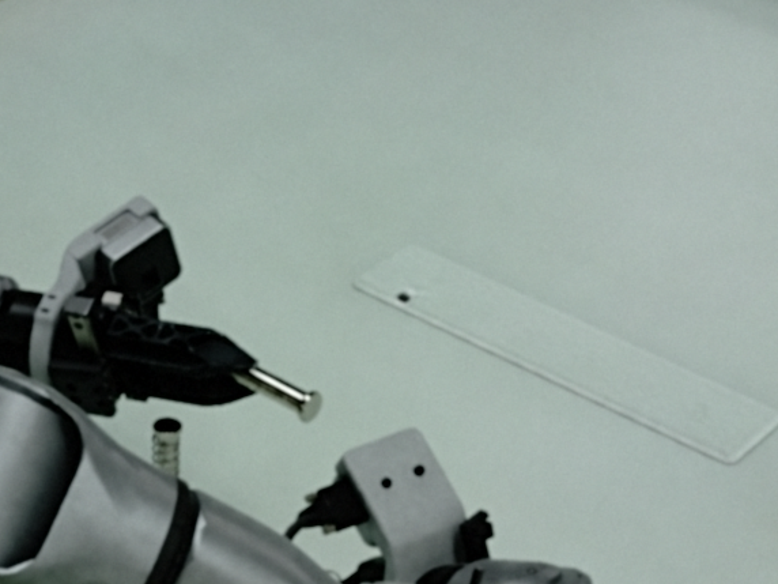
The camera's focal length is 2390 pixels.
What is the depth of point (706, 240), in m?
1.638
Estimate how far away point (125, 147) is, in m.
1.682
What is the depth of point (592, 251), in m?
1.617
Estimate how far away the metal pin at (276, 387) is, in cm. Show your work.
True size ≈ 4.2 cm
Edge pixels: (248, 370), (318, 412)
Size in the image = √((318 - 248)² + (412 - 370)²) = 82 px
Depth = focal length · true size / size in the image = 2390 · 4.2 / 82 = 122.4 cm
